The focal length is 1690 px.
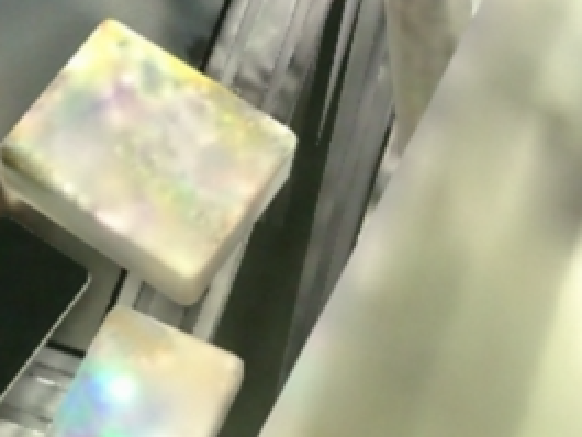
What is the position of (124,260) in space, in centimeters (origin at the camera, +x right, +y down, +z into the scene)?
(-9.8, 2.5, 99.1)

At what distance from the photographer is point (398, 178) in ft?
1.947

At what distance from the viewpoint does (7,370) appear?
970 mm

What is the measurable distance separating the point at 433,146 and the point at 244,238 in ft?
1.426

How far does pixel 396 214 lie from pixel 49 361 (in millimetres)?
441

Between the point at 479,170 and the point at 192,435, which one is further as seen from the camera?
the point at 192,435

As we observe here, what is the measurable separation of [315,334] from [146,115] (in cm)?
44.0

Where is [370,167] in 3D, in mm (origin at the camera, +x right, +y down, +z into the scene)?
(51, -33, 1095)

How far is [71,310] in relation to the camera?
0.993 m

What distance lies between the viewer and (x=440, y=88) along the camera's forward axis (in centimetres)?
60.7

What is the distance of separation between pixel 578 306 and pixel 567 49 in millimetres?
96

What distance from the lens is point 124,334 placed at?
0.962 meters

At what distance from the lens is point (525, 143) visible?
0.618m

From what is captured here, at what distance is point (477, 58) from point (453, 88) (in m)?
0.016

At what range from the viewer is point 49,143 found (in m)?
0.975

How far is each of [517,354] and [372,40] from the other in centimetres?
38.4

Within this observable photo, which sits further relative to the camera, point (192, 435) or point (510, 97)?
point (192, 435)

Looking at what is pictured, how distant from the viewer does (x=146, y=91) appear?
995 millimetres

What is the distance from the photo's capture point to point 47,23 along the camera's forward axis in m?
1.073

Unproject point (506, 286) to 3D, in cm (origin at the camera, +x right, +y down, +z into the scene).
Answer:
(7.6, 2.4, 60.4)
